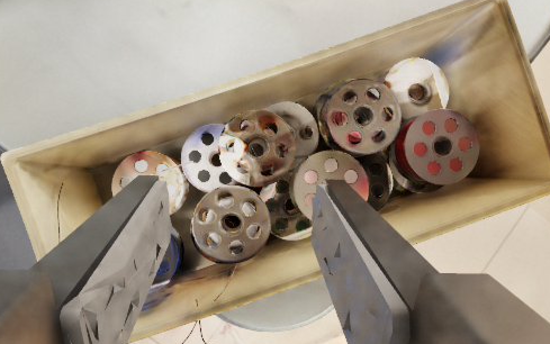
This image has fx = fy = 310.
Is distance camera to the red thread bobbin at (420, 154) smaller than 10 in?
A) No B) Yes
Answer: B
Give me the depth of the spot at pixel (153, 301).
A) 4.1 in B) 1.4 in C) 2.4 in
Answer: A
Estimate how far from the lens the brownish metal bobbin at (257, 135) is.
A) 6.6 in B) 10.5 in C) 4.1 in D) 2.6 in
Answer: C
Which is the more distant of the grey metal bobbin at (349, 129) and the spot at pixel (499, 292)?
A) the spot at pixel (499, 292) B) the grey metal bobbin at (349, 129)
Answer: B
